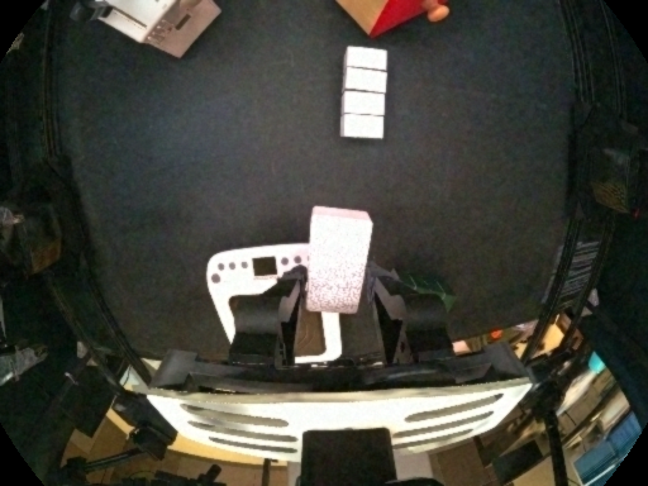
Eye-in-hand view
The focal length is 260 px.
<question>As seen in the photo, which lies farther from the camera: the white sushi slice seen at (377, 81) or the white speckled block seen at (339, 227)?</question>
<answer>The white sushi slice.</answer>
<question>Please tell me the depth of the spot at (47, 280) as seen from the camera. Round it.</question>
<answer>30 centimeters.</answer>
<question>Measure the white speckled block seen at (339, 227) to the white sushi slice seen at (377, 81), straight line. Round it.</question>
<answer>15 centimeters.</answer>
<question>how far is the spot at (424, 318) from the spot at (546, 204) in real life
Round it.</question>
<answer>36 centimeters.</answer>
